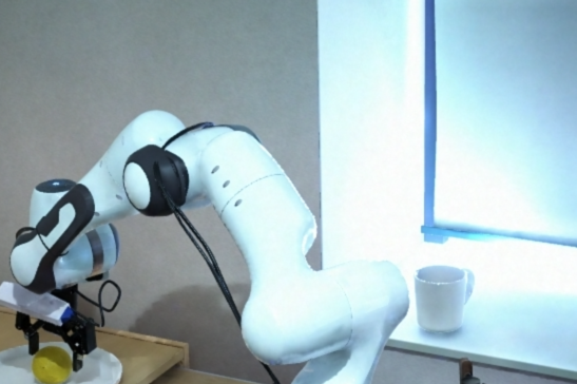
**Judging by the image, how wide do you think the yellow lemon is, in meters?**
around 0.07 meters

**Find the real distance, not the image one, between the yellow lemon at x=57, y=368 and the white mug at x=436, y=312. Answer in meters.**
around 0.66 meters

